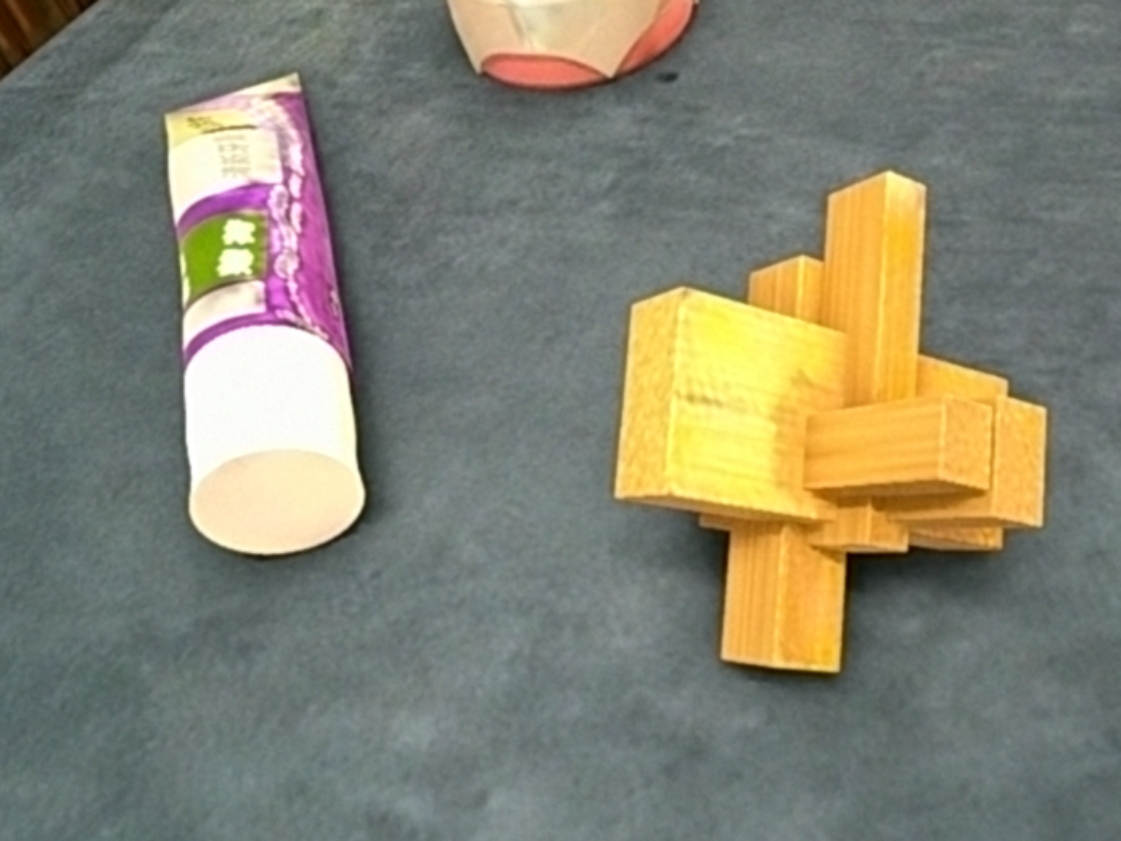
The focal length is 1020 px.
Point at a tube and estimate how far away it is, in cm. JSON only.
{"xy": [245, 275], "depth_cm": 20.8}
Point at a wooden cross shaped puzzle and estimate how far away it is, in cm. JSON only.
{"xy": [883, 465], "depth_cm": 13.4}
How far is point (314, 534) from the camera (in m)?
0.20
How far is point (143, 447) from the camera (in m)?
0.23
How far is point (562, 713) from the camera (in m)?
0.17
